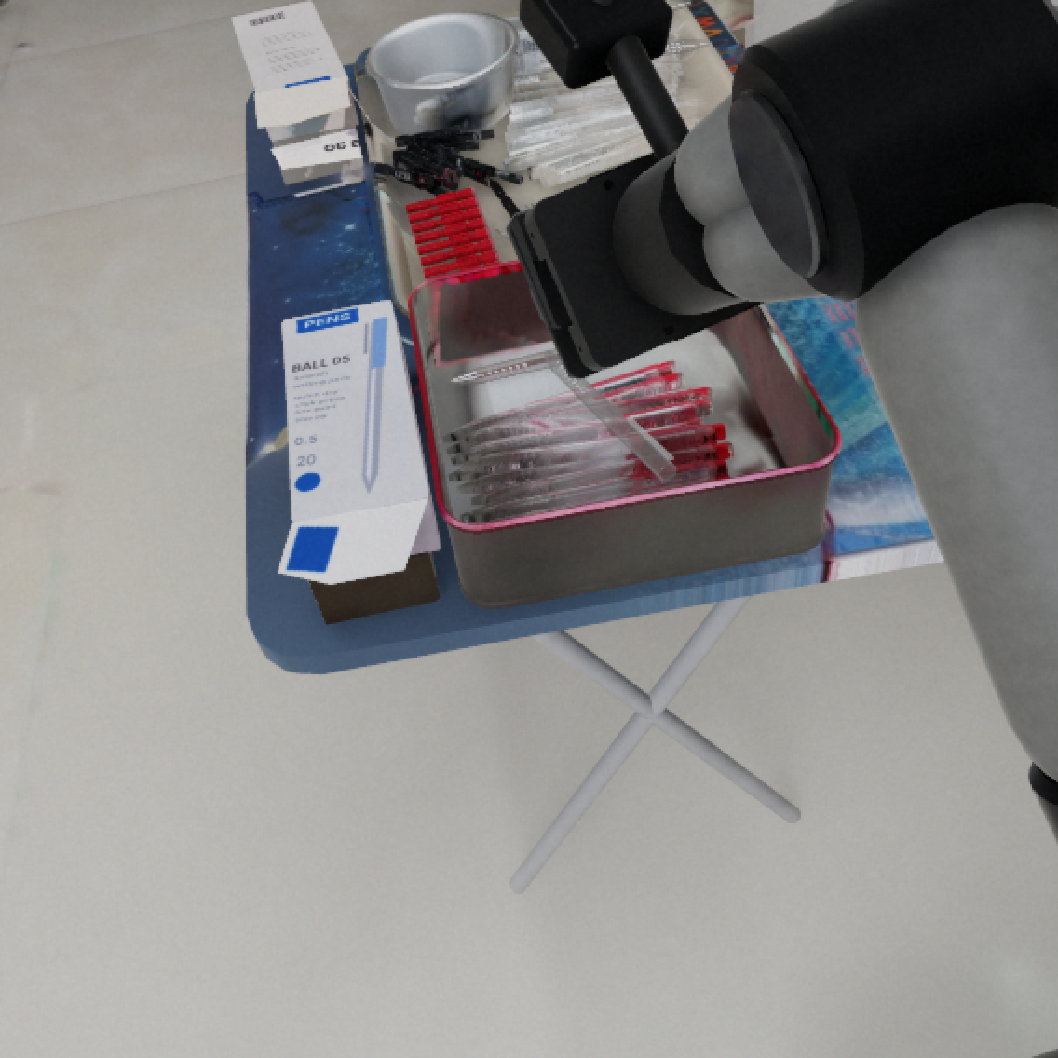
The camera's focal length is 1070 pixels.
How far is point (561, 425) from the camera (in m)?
0.549
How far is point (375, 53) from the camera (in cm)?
79.7
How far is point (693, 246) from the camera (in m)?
0.345
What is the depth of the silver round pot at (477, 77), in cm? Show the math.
True size: about 10.2 cm
Edge pixels: (372, 77), (513, 68)
Size in the image = sqrt((513 - 372)^2 + (77 - 68)^2) = 141 px
Depth = focal length * true size / size in the image = 1070 * 10.2 / 141 = 77.4 cm
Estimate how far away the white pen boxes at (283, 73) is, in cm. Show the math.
True size: about 6.4 cm
Edge pixels: (251, 81), (340, 60)
Size in the image = sqrt((340 - 251)^2 + (81 - 60)^2) = 91 px
Depth = focal length * true size / size in the image = 1070 * 6.4 / 91 = 75.3 cm
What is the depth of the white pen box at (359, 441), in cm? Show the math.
True size: about 5.9 cm
Edge pixels: (288, 455), (418, 430)
Size in the image = sqrt((418 - 288)^2 + (455 - 430)^2) = 132 px
Depth = focal length * true size / size in the image = 1070 * 5.9 / 132 = 47.8 cm
